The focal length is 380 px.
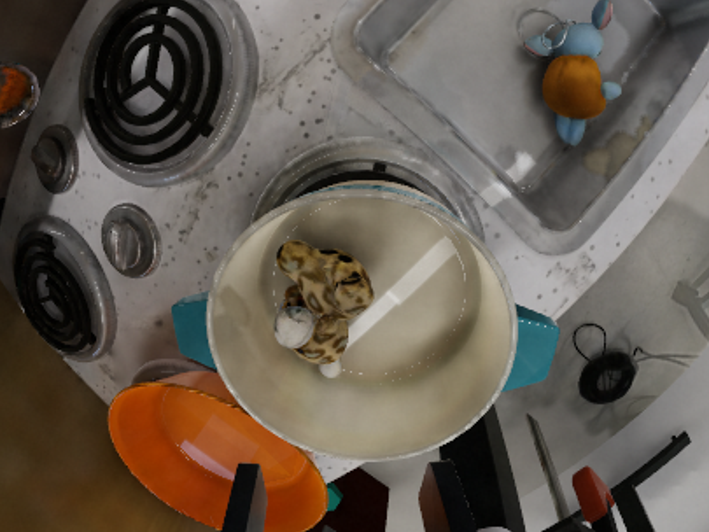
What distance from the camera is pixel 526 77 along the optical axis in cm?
22.4

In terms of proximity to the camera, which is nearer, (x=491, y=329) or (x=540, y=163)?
(x=491, y=329)

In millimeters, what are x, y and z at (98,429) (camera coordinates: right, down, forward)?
(-229, 156, 265)

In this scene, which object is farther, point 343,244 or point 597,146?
point 597,146

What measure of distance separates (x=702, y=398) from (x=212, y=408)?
1467mm

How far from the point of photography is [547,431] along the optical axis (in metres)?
0.918

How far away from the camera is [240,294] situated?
0.170 m

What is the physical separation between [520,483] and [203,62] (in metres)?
1.325

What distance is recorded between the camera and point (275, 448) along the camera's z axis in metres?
0.245

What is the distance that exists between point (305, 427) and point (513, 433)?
97.9 cm

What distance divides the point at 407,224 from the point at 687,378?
126.7cm

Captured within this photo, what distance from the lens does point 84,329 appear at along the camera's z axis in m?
0.238

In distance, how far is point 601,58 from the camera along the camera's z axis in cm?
20.9

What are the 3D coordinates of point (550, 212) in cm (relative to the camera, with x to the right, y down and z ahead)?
(12.4, -3.2, 21.3)

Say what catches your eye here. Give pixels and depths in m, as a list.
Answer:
- hob knob [121, 230]: 0.206 m
- blue orange plush toy [564, 74]: 0.187 m
- beige spotted toy [305, 321]: 0.167 m

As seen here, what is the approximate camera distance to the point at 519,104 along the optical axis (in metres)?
0.232

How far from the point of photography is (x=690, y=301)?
0.744 metres
